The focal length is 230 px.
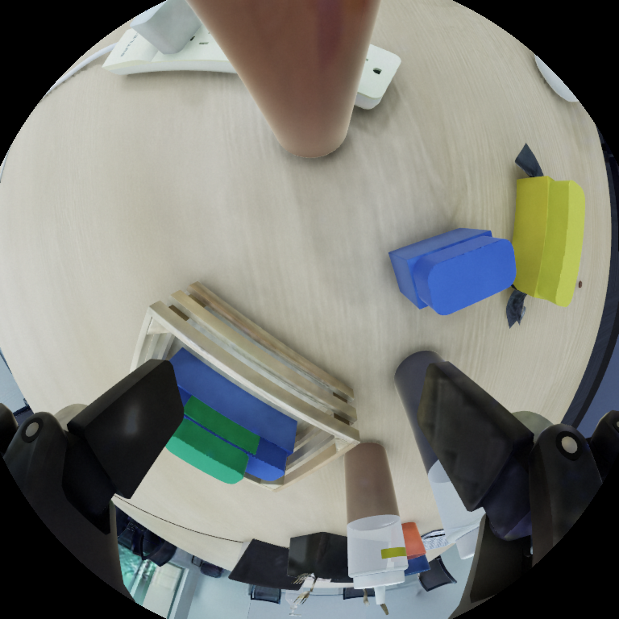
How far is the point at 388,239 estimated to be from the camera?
0.15 metres

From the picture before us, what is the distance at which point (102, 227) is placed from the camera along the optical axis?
153 millimetres

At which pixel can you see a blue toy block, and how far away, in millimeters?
[471, 255], 95 millimeters

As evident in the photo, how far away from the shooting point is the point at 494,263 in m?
0.09

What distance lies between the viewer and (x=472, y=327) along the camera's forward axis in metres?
0.17

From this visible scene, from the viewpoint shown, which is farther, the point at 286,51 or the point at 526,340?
the point at 526,340

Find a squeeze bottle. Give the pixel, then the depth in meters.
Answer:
[370, 465], 0.186 meters

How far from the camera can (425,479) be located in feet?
0.83

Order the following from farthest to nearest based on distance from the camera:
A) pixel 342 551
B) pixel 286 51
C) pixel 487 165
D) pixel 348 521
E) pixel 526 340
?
1. pixel 342 551
2. pixel 526 340
3. pixel 348 521
4. pixel 487 165
5. pixel 286 51

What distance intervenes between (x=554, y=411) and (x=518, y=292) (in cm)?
30.7

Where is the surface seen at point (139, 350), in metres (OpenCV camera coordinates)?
(-0.110, 0.026, 0.122)

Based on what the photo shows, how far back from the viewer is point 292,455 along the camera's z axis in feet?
0.62

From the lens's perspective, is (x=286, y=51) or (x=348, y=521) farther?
(x=348, y=521)

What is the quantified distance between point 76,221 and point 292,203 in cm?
24.2

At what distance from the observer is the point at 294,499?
0.28 metres

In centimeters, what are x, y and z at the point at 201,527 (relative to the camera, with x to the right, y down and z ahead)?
(-31.0, 62.4, 41.3)

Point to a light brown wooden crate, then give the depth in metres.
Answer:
(276, 369), 0.148 metres

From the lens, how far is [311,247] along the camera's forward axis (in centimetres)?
15.6

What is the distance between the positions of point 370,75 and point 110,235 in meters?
0.24

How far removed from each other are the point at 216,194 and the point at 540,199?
0.24m

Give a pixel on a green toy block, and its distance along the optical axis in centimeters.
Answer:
(226, 460), 13.0 centimeters
